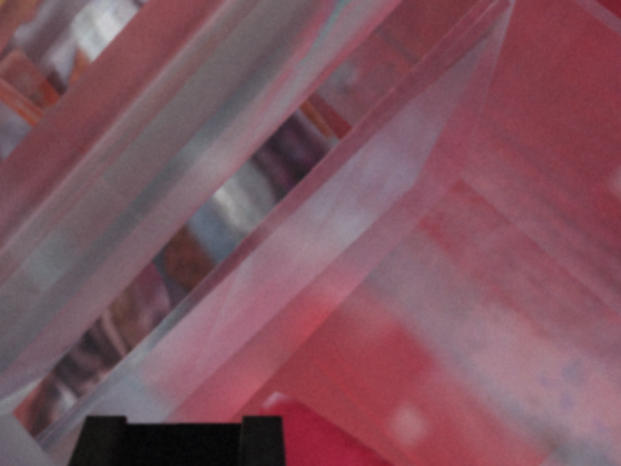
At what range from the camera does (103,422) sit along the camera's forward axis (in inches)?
4.13

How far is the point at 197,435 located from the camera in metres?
0.105

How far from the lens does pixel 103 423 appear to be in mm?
105

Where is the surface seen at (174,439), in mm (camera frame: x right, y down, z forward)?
(-15, 24, 104)

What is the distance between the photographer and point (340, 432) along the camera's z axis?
0.151m

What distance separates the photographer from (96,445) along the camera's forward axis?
4.03 inches

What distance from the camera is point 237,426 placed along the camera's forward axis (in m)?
0.106

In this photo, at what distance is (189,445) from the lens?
0.103 m

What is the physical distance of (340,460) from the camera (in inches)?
5.91

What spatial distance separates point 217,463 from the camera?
3.99 inches
